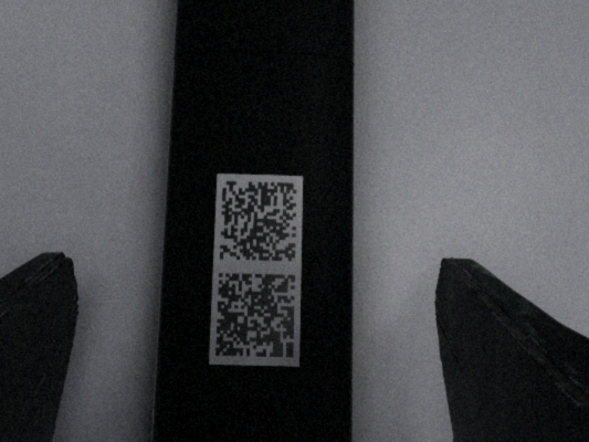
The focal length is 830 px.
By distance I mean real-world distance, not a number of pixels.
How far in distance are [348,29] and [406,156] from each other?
3.2 cm

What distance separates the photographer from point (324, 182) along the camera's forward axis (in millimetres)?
174

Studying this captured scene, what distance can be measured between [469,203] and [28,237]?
0.099 meters

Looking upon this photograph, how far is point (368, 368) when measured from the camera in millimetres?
180

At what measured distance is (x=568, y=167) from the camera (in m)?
0.192

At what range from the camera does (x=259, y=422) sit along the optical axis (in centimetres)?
16.2

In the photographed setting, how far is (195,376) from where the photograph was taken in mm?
164

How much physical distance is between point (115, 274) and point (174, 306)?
0.022 metres

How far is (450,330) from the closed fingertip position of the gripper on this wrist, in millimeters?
36

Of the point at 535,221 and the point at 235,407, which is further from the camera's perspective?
the point at 535,221

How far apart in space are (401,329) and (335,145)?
0.140 feet

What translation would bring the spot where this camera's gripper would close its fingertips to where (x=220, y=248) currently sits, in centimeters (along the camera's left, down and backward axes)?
(0.9, 0.2, -2.8)

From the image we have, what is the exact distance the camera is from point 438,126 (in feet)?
0.635

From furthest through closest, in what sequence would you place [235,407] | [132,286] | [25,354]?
[132,286] > [235,407] > [25,354]

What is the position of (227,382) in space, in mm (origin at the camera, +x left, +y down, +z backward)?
(13, 32, -163)

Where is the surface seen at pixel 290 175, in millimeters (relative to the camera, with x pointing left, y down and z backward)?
(1, -10, -174)

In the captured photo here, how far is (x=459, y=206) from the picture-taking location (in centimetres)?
18.9

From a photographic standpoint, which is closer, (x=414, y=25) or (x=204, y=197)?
(x=204, y=197)

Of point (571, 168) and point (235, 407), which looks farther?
point (571, 168)

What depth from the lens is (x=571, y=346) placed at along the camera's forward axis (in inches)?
4.07

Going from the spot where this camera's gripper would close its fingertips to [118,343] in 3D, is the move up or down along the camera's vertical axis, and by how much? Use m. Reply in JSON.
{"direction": "down", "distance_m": 0.022}

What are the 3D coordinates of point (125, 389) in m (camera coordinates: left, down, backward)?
(0.036, 0.036, -0.178)

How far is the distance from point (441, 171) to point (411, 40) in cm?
3.3

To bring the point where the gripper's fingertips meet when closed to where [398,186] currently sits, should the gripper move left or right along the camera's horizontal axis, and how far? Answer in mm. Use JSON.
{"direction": "right", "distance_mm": 30}

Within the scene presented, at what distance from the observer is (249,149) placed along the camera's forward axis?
0.175 meters

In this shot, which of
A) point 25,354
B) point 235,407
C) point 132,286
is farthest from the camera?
point 132,286

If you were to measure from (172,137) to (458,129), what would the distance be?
2.59 inches
